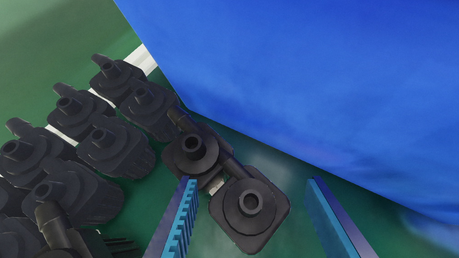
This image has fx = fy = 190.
How far do the fingertips need to slide left or right to match up with the surface at column 331, row 143?
Answer: 6.2 centimetres right, more or less.
how far left-right is the surface at column 194, row 127 relative to the hand
Answer: 3.7 centimetres left, approximately.
How far must the end effector move forward until its tips are level with the surface at column 194, row 127?
Answer: The surface at column 194, row 127: 4.7 centimetres.
I need the approach-axis distance from the fingertips to the surface at column 331, row 143.
Answer: Roughly 4.6 centimetres.
